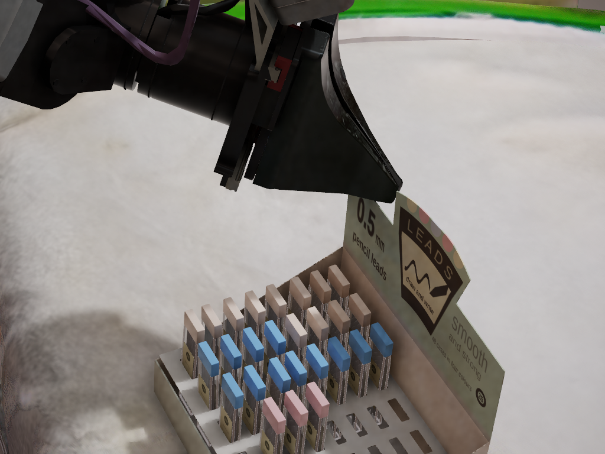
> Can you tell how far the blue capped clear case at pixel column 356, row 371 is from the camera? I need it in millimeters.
917 mm
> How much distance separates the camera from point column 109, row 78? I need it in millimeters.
809 mm
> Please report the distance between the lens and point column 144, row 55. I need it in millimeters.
831 mm
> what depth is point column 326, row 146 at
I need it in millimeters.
860 mm
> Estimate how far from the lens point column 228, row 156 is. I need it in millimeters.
853 mm
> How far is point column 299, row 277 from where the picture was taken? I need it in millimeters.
955 mm
